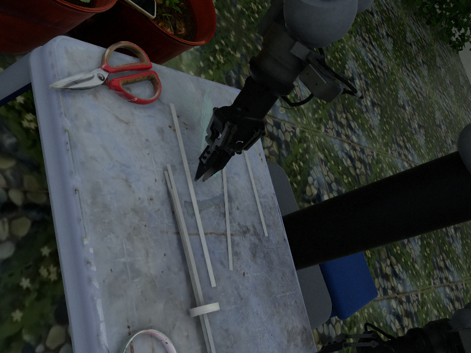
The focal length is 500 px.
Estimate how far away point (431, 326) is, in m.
0.837
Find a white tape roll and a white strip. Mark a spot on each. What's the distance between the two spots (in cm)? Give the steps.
White tape roll: at (200, 309), depth ≈ 66.1 cm
White strip: at (172, 107), depth ≈ 80.7 cm
Difference in the image plane ≈ 29.4 cm
Depth difference = 80.7 - 66.1 = 14.6 cm
Total distance = √(difference in the image plane² + depth difference²) = √(29.4² + 14.6²) = 32.8 cm
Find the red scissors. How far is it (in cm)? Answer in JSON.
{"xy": [84, 77], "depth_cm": 67.9}
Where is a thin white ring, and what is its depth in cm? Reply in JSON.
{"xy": [122, 348], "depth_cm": 57.7}
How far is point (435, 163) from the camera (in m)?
0.927
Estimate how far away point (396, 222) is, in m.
0.953
